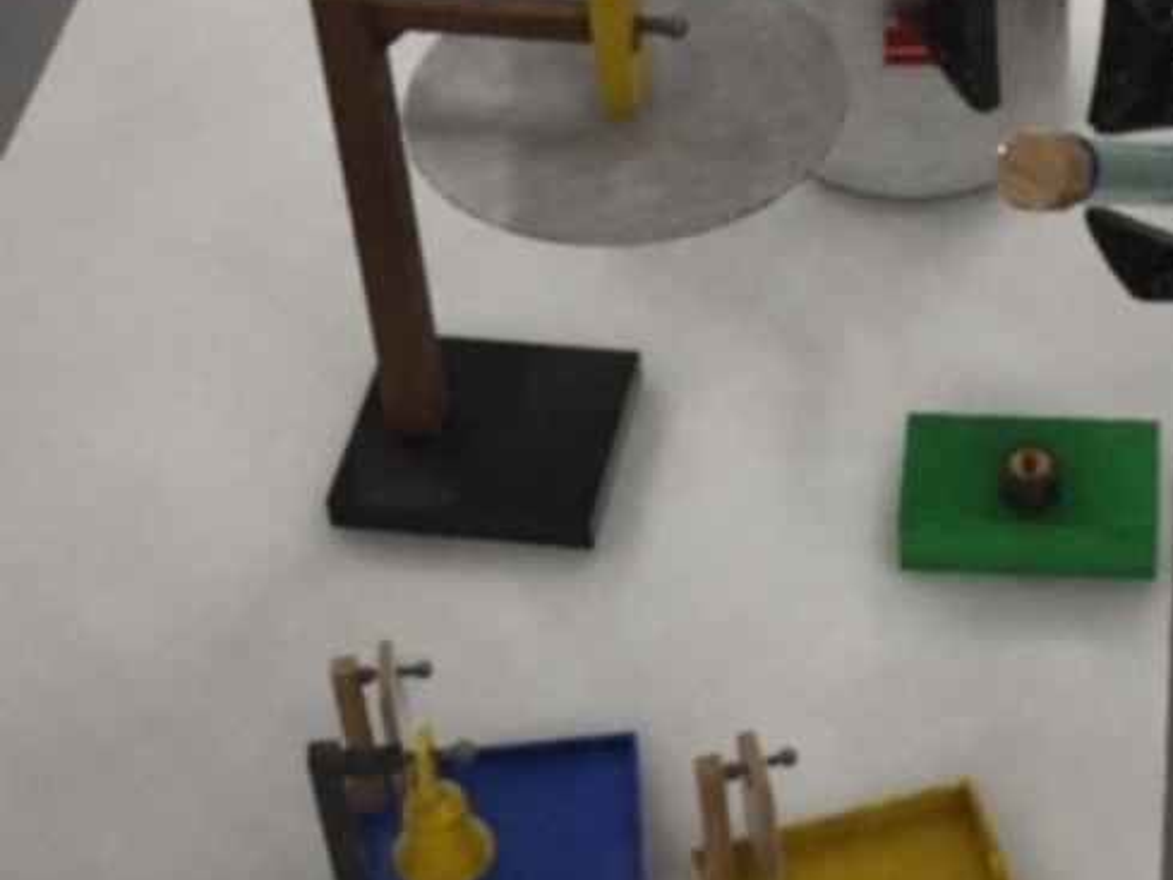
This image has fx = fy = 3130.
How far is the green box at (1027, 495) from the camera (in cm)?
135.4
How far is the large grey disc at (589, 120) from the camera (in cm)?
133.9
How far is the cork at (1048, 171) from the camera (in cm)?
116.5
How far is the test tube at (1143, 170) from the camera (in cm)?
122.5
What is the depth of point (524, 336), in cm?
148.3
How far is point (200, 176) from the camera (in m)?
1.576
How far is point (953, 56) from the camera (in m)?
1.185
